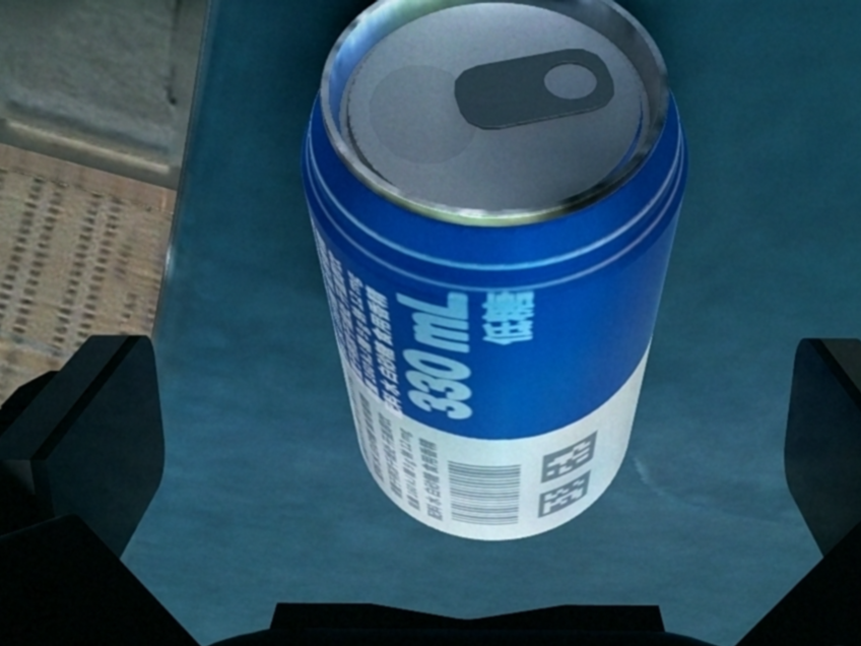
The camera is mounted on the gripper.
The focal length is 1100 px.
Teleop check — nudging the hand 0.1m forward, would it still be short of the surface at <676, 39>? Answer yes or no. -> no
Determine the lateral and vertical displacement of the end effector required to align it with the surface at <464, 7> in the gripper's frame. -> 0.002m to the left, 0.046m up
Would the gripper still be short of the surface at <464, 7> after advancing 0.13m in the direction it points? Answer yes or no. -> no
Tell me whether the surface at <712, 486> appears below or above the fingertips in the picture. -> below
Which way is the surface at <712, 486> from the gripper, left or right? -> right
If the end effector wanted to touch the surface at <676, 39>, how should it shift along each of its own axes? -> 0.037m to the right, 0.039m up, 0.070m forward
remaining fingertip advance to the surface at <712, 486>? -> about 0.179m
